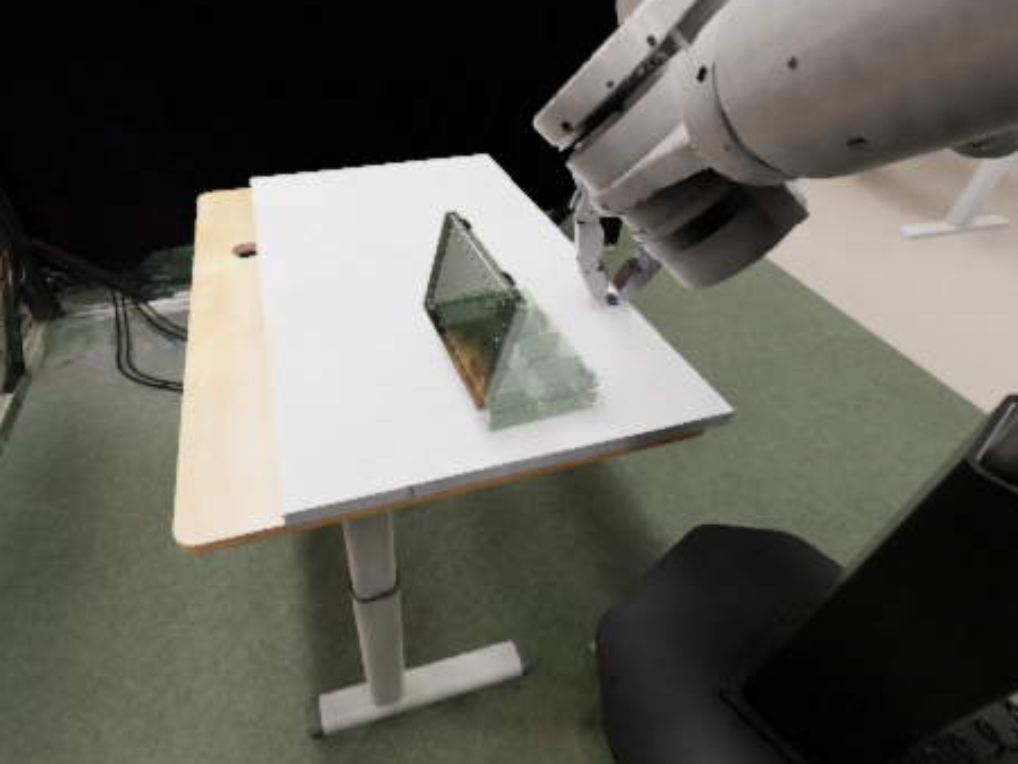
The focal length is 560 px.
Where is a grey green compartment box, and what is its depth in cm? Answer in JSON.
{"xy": [498, 322], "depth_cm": 52.7}
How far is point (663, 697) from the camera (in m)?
0.793
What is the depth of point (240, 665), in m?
1.061
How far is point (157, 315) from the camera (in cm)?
185.2
